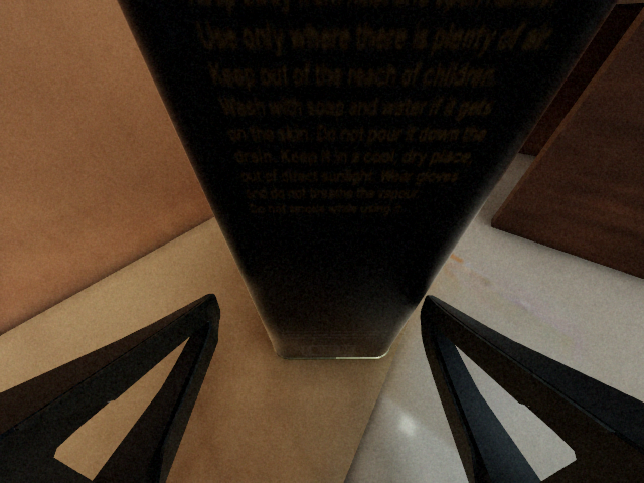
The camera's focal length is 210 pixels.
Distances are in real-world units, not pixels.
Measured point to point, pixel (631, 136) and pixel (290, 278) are twenty-eight centimetres apart.
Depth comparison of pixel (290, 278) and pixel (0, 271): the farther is pixel (0, 271).
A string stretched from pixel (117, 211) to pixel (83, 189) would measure three centimetres.
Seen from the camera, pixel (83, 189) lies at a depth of sixteen centimetres.
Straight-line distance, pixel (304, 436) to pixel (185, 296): fourteen centimetres.
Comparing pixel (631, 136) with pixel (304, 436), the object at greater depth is pixel (631, 136).
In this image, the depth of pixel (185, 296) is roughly eighteen centimetres.
